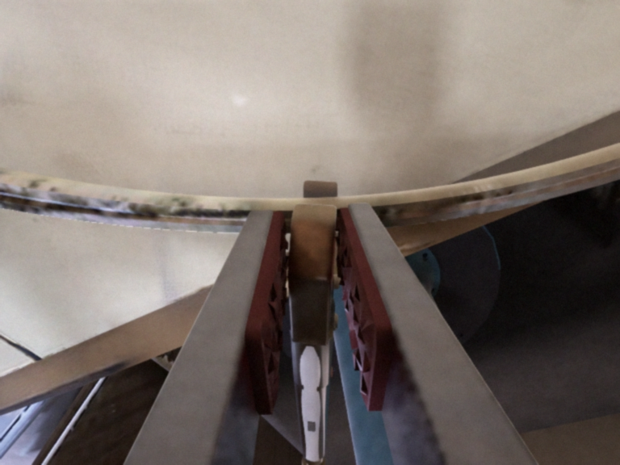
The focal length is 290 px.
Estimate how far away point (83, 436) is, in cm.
61.5
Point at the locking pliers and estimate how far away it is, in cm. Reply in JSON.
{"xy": [314, 221], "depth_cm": 6.1}
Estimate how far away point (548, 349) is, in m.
1.084
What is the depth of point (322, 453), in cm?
13.8
